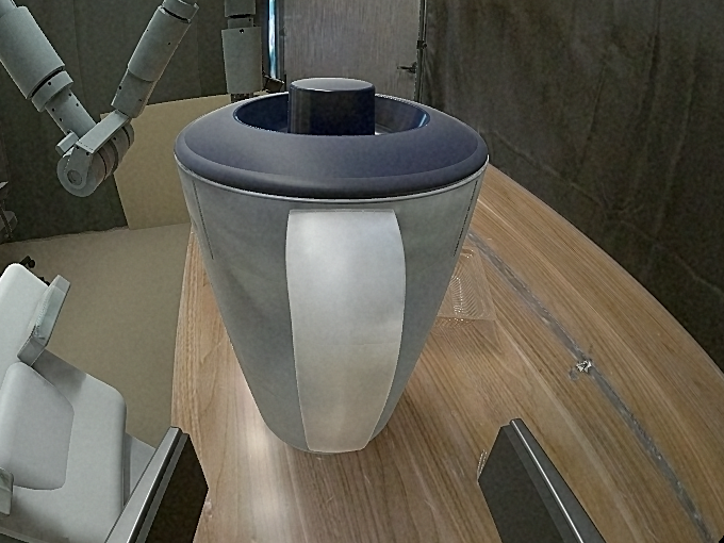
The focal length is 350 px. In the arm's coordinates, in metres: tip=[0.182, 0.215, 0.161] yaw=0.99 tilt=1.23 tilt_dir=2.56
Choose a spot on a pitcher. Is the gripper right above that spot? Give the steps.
Pitcher: at (361, 298)
Where the gripper would land: (331, 539)
Offset right in the picture ≈ 0.003 m
Offset up in the picture ≈ 0.035 m
Picture right, in the arm's axes = (cos(yaw), sin(yaw)) = (cos(0.99), sin(0.99)) = (0.549, 0.836)
Picture up, in the arm's axes = (-sin(yaw), cos(yaw)) = (-0.836, 0.549)
Move = offset right × picture right + offset up × picture up = 0.003 × (0.549, 0.836) + 0.035 × (-0.836, 0.549) = (-0.028, 0.022) m
New position = tip + move = (0.182, 0.215) + (-0.028, 0.022) = (0.154, 0.237) m
Distance to move = √((-0.028)² + 0.022²) = 0.036 m
Lined up (within 0.02 m)? 0.036 ≥ 0.02, so no
